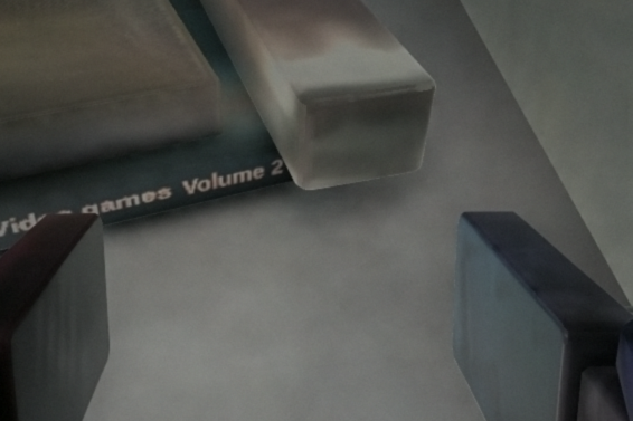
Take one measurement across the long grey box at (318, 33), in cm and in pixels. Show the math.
Real span ≈ 4.2 cm
Edge pixels: (239, 75), (368, 8)
Apparent span = √((368 − 239)² + (75 − 8)²) = 145 px
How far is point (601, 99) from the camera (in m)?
0.183
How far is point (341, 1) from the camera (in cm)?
20.1
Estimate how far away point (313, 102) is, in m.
0.162
